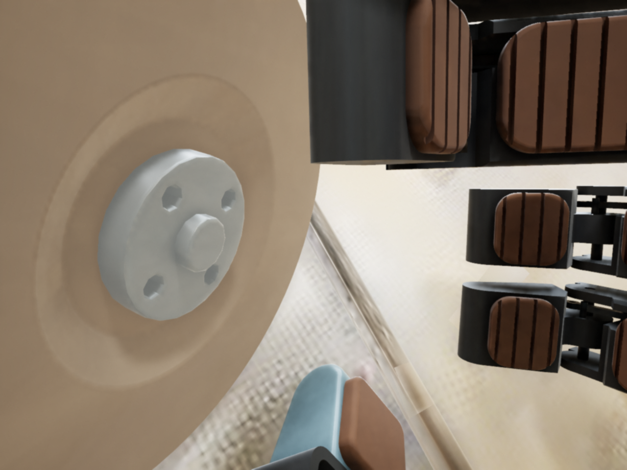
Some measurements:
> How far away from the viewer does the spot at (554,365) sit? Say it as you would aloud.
one hundred five millimetres
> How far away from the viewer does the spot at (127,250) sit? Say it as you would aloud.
sixty-one millimetres
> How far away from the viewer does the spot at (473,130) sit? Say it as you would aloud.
sixty-five millimetres
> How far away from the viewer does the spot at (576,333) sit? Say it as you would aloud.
one hundred seven millimetres
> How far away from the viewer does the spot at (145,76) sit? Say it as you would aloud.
fifty-six millimetres
